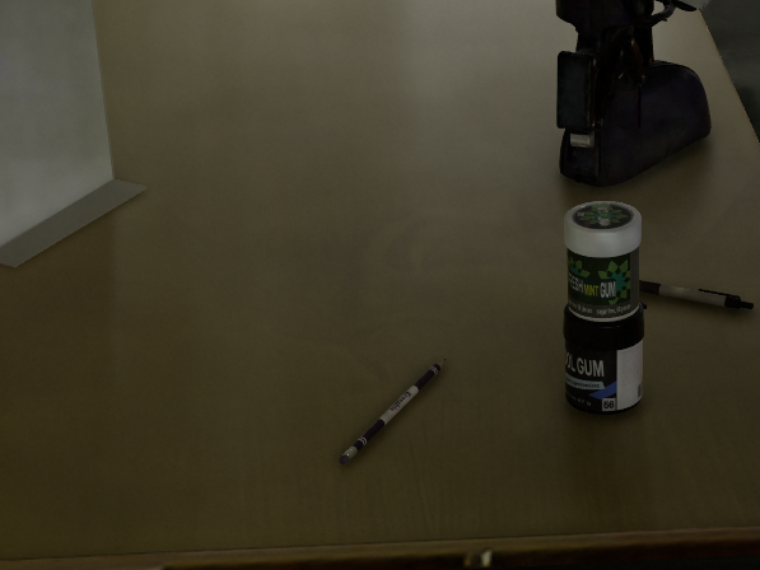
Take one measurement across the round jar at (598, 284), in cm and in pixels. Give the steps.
Physical span ≈ 5.6 cm
Edges: (568, 284), (639, 284)
Span in pixels = 639 − 568 = 71 px
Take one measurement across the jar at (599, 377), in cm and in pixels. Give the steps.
Physical span ≈ 6.1 cm
Edges: (565, 377), (642, 377)
Span in pixels = 642 − 565 = 77 px
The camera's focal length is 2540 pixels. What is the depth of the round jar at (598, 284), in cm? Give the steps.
Distance = focal length × physical span ÷ span in pixels = 2540 × 5.6 ÷ 71 = 200.3 cm
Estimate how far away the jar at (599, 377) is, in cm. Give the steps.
Distance = focal length × physical span ÷ span in pixels = 2540 × 6.1 ÷ 77 = 201.2 cm
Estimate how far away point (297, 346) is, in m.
2.185
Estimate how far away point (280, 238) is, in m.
2.395
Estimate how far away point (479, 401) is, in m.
2.075
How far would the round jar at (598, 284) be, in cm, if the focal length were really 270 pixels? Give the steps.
Distance = focal length × physical span ÷ span in pixels = 270 × 5.6 ÷ 71 = 21.3 cm
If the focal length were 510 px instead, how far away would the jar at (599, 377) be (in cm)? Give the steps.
Distance = focal length × physical span ÷ span in pixels = 510 × 6.1 ÷ 77 = 40.4 cm
